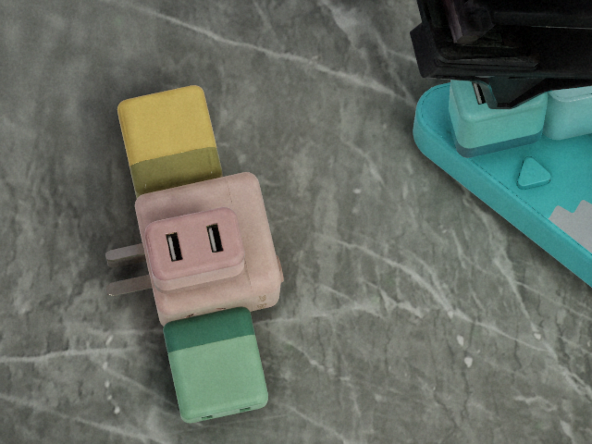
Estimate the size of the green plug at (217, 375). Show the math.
True size ≈ 4.8 cm
Edge pixels: (204, 313), (226, 415)
Size in pixels = √((226 - 204)² + (415 - 313)²) = 104 px
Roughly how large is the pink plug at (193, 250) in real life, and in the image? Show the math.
True size ≈ 4.1 cm
Edge pixels: (149, 260), (242, 240)
Size in pixels = √((242 - 149)² + (260 - 240)²) = 95 px
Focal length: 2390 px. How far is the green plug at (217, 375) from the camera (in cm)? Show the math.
Distance = focal length × true size / size in pixels = 2390 × 4.8 / 104 = 110.3 cm
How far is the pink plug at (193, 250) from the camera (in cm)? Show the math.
Distance = focal length × true size / size in pixels = 2390 × 4.1 / 95 = 103.1 cm
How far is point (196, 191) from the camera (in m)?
1.09
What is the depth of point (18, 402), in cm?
112.8
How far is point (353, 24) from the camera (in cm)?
116.9
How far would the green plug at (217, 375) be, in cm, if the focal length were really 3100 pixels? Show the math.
Distance = focal length × true size / size in pixels = 3100 × 4.8 / 104 = 143.1 cm
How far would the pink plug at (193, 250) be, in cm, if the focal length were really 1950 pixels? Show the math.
Distance = focal length × true size / size in pixels = 1950 × 4.1 / 95 = 84.2 cm
